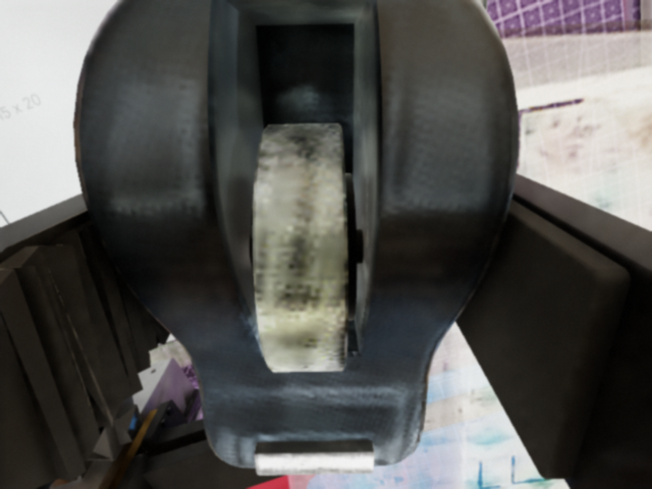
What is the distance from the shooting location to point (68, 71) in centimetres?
21.0

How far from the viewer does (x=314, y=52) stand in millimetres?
76

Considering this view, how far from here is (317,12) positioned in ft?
0.204

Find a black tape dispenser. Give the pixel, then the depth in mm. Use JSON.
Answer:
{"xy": [251, 156], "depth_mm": 67}

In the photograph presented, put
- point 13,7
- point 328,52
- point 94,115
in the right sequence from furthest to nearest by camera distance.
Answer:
point 13,7
point 328,52
point 94,115

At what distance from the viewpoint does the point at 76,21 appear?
201mm

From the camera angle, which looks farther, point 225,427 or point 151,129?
point 225,427

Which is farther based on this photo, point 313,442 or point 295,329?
point 313,442

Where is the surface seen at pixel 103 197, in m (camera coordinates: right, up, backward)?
(-0.027, 0.006, -0.047)

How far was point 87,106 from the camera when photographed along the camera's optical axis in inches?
1.77

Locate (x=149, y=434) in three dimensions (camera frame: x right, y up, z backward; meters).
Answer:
(-0.090, -0.097, -0.197)

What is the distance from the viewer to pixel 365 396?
0.082 meters

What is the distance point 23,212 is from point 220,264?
25.6 cm

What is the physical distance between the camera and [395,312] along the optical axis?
0.208 ft

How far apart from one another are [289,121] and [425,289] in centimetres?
4.6

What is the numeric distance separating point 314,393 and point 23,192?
246 mm

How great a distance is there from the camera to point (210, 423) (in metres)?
0.082
